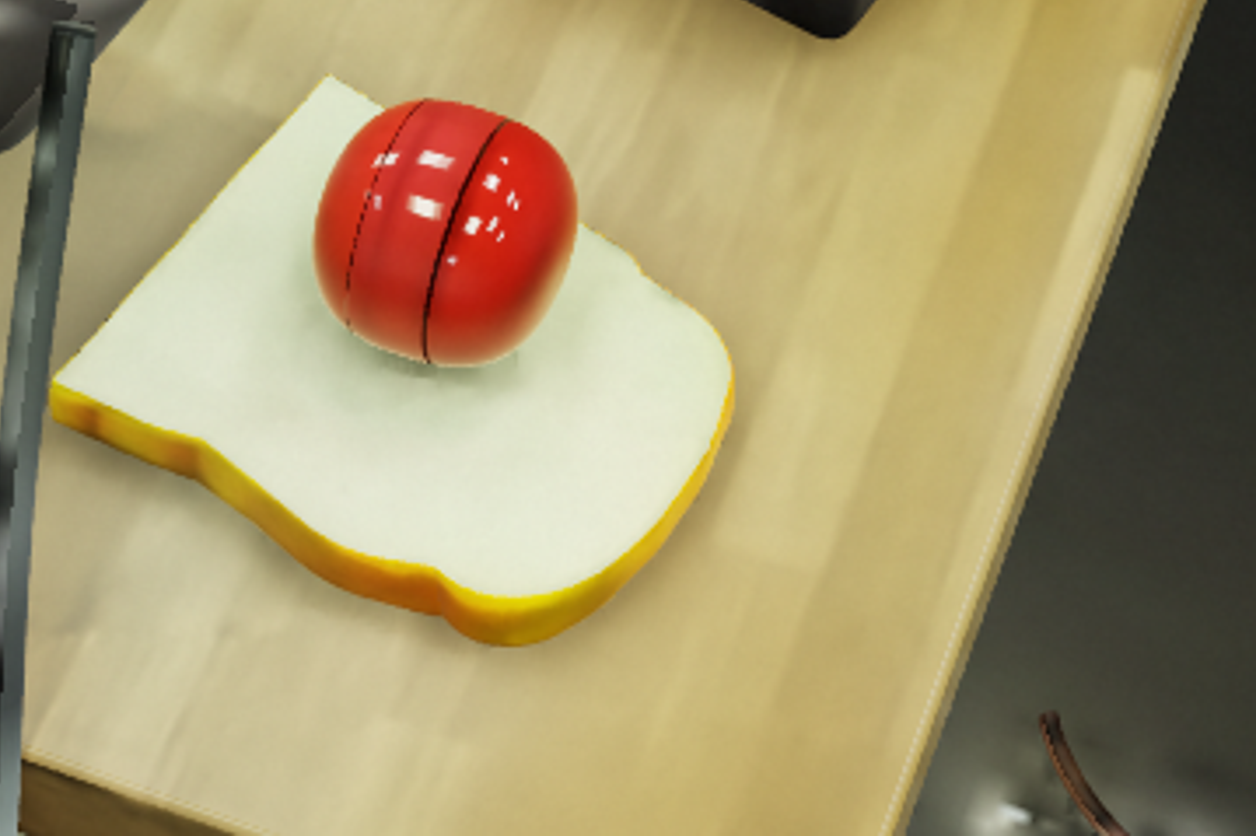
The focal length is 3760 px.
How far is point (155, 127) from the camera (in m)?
0.900
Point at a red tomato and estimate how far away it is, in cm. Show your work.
Position in the image: (428, 187)
Endpoints: (376, 345), (461, 101)
Size in pixels = √((461 - 376)² + (345 - 101)²) = 258 px
Actual size ≈ 5.7 cm
Distance from the camera = focal length · actual size / size in pixels = 3760 · 5.7 / 258 = 83.1 cm
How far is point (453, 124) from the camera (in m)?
0.815
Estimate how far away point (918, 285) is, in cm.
88.5
